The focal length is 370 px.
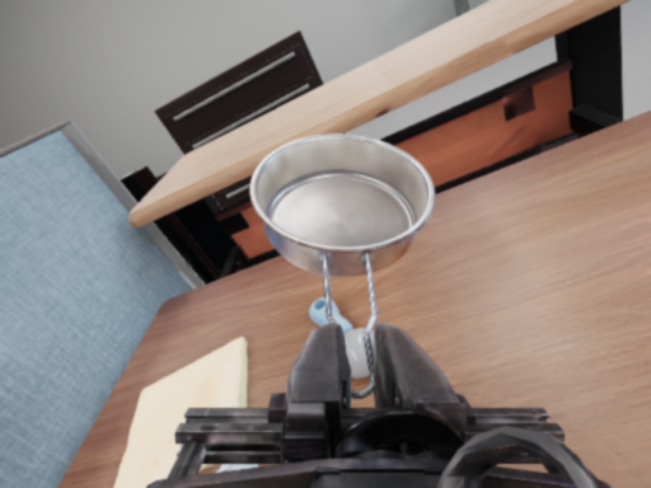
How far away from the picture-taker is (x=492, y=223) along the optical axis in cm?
31.2

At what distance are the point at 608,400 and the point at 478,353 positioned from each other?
0.064 meters

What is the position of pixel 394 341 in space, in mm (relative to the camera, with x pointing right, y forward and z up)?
(23, 123, -33)

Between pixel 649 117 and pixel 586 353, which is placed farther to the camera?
pixel 649 117

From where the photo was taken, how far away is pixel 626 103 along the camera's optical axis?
1.506m

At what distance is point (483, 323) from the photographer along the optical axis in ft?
0.783

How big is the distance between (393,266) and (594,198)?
0.533 feet

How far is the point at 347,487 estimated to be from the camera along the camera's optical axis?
0.233 feet

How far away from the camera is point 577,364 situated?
194 mm

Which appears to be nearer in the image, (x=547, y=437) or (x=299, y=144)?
(x=547, y=437)

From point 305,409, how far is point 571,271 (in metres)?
0.226

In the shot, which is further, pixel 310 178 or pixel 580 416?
pixel 310 178

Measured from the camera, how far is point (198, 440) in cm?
9.3

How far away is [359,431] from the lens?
0.083 metres

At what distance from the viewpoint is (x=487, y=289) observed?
0.851 feet

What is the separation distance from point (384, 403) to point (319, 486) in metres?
0.041

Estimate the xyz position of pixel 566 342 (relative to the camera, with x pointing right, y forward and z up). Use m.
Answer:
(0.135, 0.206, -0.055)
